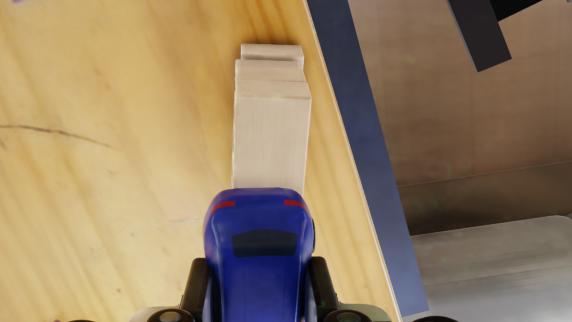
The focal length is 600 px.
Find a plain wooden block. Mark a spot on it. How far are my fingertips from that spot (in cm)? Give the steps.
Where the fingertips would meet: at (257, 287), depth ≈ 18.8 cm
Plain wooden block: at (255, 54), depth ≈ 23.8 cm
Ahead = object depth − fingertip depth = 23.8 − 18.8 = 5.0 cm
Right of the fingertips ≈ 0.0 cm
Down from the fingertips ≈ -7.7 cm
Straight-line distance = √(ahead² + right² + down²) = √(5.0² + 0.0² + (-7.7)²) = 9.2 cm
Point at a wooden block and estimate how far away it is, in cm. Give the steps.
Pixel: (276, 121)
Opposite edges: (234, 137), (308, 140)
Span in the image = √((308 − 234)² + (140 − 137)²) = 74 px
Physical span ≈ 2.5 cm
Distance = focal length × physical span / span in the image = 600 × 2.5 / 74 = 20.3 cm
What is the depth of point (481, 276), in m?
1.051
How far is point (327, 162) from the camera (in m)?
0.273
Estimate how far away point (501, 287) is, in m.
1.044
